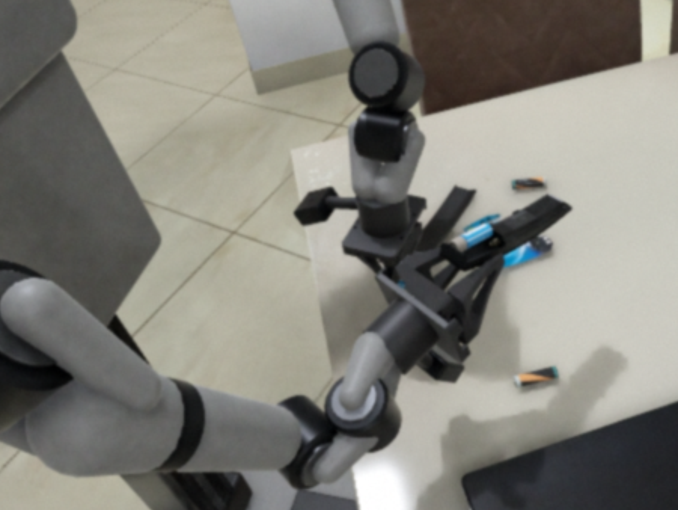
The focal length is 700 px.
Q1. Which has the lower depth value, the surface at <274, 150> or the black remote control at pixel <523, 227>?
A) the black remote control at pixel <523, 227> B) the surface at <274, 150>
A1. A)

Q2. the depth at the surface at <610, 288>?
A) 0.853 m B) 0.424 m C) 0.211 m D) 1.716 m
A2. A)

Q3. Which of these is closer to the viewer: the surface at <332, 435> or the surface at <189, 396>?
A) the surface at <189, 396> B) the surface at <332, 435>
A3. A)

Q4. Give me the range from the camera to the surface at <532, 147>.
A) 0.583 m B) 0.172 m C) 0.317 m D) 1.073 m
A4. D)

